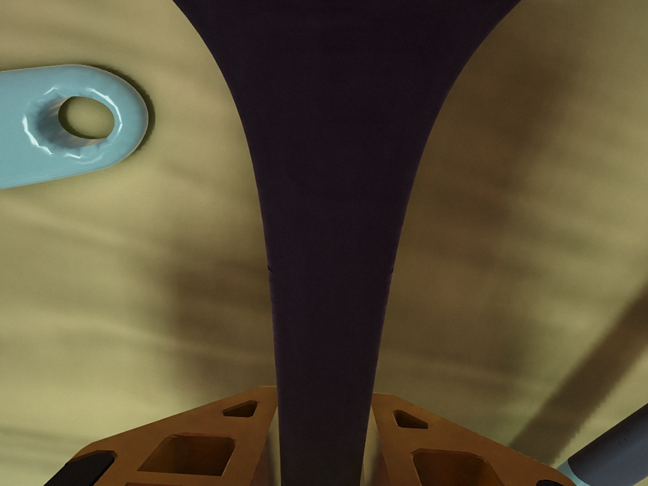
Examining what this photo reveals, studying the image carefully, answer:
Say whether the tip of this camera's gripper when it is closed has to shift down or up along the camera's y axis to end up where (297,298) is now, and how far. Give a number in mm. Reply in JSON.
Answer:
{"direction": "up", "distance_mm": 27}

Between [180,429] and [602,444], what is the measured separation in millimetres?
98

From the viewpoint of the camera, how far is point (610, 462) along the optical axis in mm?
110

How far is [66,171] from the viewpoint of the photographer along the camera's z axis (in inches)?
3.88

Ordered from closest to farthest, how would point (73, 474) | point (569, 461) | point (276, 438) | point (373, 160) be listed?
point (373, 160), point (73, 474), point (276, 438), point (569, 461)

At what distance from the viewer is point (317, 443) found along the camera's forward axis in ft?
0.227

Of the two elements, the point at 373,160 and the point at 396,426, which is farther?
the point at 396,426

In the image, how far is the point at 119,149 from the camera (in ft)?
0.320

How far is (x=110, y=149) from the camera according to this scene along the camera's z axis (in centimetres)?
9.7

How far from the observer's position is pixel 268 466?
0.253 ft

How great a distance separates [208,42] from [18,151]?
0.265ft

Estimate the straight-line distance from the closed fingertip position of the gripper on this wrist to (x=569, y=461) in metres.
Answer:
0.071

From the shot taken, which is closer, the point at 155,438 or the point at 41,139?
the point at 155,438

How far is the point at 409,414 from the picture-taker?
0.081 meters

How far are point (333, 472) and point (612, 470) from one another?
0.253 ft

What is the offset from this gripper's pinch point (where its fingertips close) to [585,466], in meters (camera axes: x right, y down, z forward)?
(0.064, 0.021, 0.020)

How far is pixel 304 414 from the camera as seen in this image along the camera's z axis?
0.065 m

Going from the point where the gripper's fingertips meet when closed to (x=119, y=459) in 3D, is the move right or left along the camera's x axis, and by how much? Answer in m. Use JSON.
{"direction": "left", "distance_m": 0.028}

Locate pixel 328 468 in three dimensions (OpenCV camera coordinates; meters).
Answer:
(0.001, 0.036, 0.074)

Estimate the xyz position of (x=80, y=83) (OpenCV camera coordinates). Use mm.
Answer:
(-48, -31, 91)

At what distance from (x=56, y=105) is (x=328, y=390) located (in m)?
0.083

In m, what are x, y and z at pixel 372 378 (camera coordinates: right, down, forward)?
(0.006, 0.018, 0.061)

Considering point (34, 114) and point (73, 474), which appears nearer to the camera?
point (73, 474)

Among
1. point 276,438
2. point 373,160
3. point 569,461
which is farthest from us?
point 569,461

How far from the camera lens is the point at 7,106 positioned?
0.300 ft

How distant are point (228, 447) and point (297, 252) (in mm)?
43
